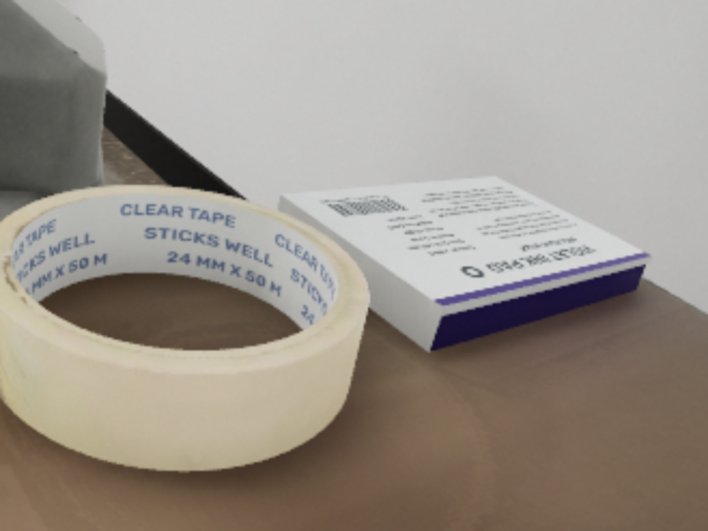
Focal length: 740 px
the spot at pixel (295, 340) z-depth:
0.15 meters
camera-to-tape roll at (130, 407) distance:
0.13 meters
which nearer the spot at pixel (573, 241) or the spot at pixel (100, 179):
the spot at pixel (573, 241)
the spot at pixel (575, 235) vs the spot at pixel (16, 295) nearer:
the spot at pixel (16, 295)
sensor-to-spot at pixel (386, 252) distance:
0.22 meters
